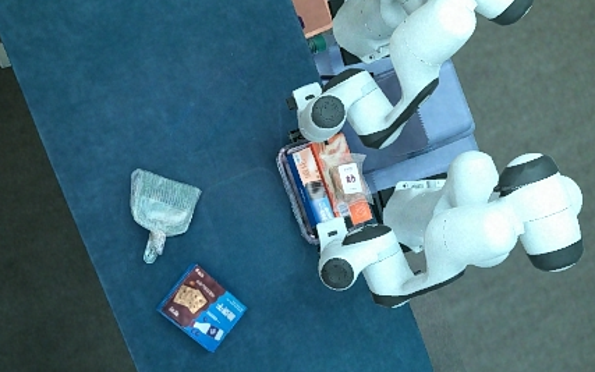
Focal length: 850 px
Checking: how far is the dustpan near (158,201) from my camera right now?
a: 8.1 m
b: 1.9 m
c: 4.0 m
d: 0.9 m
b
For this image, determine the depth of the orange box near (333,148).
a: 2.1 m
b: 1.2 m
a
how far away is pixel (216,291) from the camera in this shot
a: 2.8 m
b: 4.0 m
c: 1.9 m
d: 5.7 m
c
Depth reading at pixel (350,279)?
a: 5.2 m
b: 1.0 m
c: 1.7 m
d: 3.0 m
c
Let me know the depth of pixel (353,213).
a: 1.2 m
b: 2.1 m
b
